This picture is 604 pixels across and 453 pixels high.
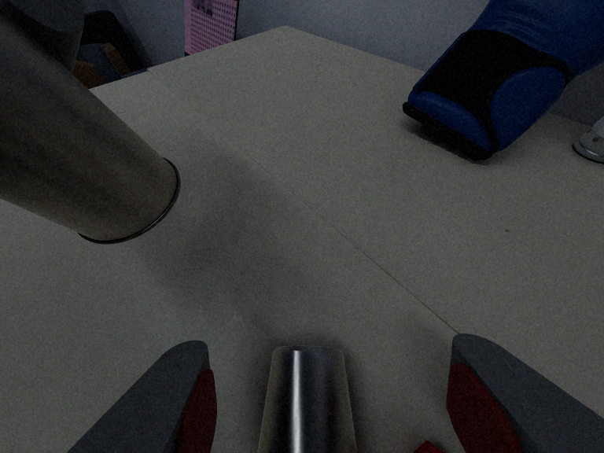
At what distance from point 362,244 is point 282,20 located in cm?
76.7

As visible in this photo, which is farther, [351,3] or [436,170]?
[351,3]

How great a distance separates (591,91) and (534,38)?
0.20m

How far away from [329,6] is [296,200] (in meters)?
0.56

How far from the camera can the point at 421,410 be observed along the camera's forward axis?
5.31 inches

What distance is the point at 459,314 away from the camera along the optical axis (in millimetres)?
165

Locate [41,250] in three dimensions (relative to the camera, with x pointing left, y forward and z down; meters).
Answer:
(0.272, 0.208, 0.025)

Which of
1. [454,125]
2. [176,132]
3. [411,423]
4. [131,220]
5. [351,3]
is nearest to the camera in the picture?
[131,220]

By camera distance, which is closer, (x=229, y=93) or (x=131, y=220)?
(x=131, y=220)

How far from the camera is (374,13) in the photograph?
16.61 inches

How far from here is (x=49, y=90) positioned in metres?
0.06

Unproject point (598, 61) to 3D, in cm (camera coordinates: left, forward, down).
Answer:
(-28.9, 19.3, -16.0)

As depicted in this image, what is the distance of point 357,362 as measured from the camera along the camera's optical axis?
0.15m

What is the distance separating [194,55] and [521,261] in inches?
27.94

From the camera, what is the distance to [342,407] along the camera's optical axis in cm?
10.4

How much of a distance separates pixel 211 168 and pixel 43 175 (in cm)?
21.1

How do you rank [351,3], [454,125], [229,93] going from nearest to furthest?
[454,125] < [229,93] < [351,3]

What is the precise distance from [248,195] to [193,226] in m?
0.07

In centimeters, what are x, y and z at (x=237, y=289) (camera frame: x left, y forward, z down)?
(5.8, 18.1, 5.8)

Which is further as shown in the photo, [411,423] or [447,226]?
[447,226]

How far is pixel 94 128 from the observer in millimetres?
75

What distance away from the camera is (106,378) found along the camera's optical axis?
0.15 metres

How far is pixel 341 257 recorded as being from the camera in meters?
0.20
